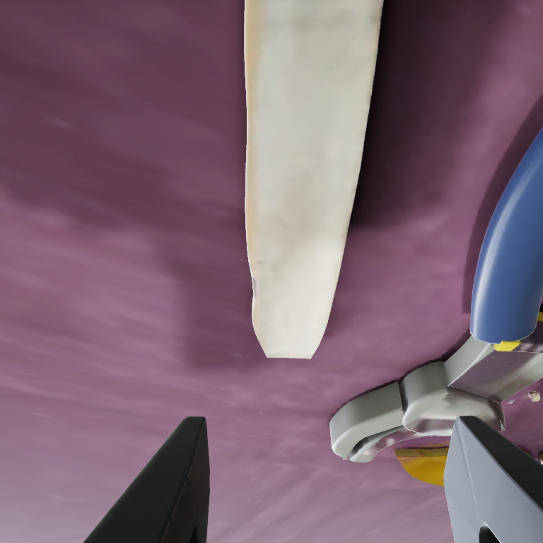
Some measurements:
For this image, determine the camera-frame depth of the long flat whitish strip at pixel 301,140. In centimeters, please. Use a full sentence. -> The range from the camera to the long flat whitish strip at pixel 301,140 is 12.5 centimeters.
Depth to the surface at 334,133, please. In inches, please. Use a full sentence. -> The distance between the lens and the surface at 334,133 is 4.9 inches.
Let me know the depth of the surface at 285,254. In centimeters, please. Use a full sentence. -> The range from the camera to the surface at 285,254 is 15.2 centimeters.
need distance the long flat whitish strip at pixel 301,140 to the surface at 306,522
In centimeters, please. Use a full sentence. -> Taking depth into account, the long flat whitish strip at pixel 301,140 and the surface at 306,522 are 27.1 centimeters apart.
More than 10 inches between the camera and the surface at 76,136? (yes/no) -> no
